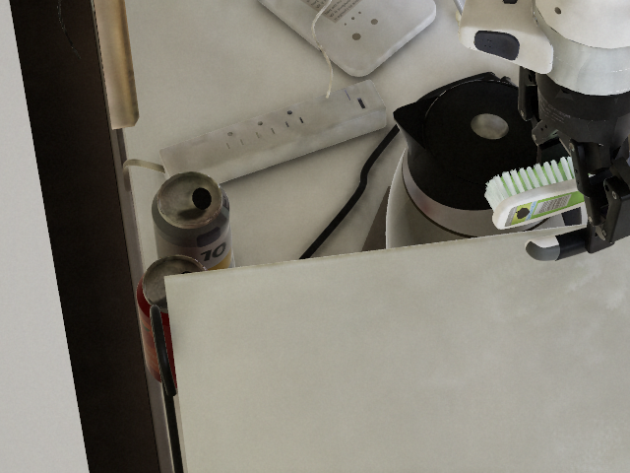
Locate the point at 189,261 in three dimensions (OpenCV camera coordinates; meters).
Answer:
(-0.102, 0.020, 1.986)

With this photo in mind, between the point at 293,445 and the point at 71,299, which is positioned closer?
the point at 293,445

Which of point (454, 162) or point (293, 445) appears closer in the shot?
point (293, 445)

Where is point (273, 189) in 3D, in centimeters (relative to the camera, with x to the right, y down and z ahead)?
(-3.7, -4.2, 216.8)

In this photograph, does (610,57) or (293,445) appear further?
(293,445)

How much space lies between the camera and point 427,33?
226.2 centimetres

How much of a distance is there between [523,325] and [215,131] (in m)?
0.525

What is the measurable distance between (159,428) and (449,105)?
2.988 ft

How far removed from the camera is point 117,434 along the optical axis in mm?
2888

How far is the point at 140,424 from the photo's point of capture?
2.895m

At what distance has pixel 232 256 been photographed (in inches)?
82.10

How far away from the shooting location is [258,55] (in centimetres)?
225.1

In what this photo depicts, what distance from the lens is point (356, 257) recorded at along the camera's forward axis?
1.759 meters

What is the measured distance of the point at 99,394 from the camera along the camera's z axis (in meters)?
2.918

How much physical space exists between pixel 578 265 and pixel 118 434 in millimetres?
1231

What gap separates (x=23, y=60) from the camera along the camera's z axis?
3197 millimetres

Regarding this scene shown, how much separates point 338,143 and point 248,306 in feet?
1.579
